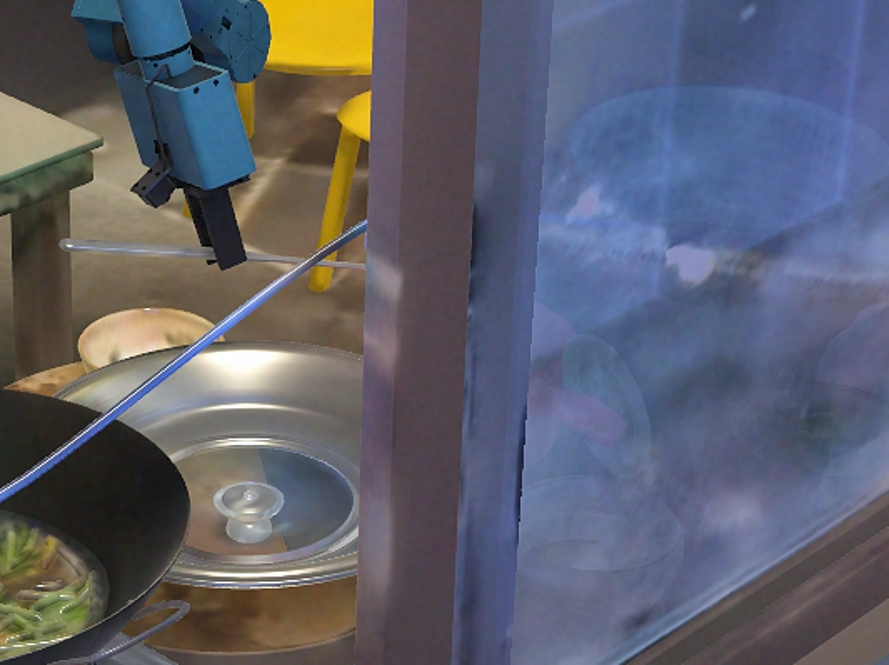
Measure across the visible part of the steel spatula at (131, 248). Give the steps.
Real size ≈ 13.1 cm
Edges: (58, 244), (213, 253)
Apparent size = √((213 - 58)² + (253 - 244)²) = 155 px
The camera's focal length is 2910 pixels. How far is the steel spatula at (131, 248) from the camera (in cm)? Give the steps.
Distance = focal length · real size / apparent size = 2910 · 13.1 / 155 = 245.9 cm
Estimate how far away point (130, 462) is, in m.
1.963
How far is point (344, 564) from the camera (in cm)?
201.3
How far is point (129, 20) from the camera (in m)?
2.274
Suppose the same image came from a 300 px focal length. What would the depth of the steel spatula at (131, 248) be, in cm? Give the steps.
Distance = focal length · real size / apparent size = 300 · 13.1 / 155 = 25.4 cm
